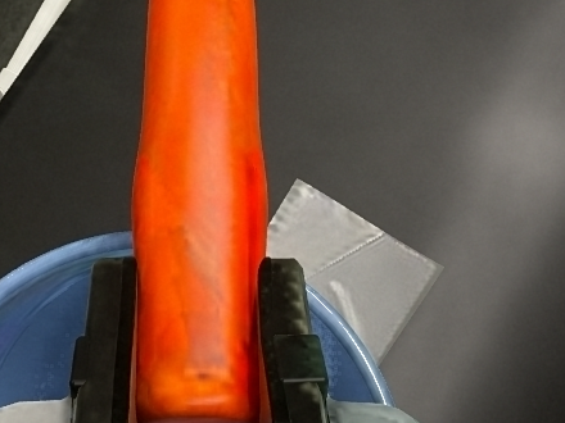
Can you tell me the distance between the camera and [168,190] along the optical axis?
0.161 metres

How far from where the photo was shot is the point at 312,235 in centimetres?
34.8

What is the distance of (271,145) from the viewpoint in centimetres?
35.3

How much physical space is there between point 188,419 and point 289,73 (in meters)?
0.215

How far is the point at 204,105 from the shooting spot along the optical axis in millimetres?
164

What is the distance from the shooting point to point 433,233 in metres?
0.349

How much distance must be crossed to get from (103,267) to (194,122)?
2.3 centimetres

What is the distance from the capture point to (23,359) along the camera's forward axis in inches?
9.59

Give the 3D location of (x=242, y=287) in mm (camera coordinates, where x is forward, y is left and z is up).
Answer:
(159, 5, -10)

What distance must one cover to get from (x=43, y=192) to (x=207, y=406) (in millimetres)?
211

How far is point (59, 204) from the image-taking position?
349 millimetres

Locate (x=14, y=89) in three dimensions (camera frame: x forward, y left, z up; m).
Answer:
(0.355, 0.079, 0.036)

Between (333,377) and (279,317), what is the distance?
84mm

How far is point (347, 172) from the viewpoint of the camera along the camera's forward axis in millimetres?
352

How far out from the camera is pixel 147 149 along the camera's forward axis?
0.165 m

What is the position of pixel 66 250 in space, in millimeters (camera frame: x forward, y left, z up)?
(210, 38, -7)
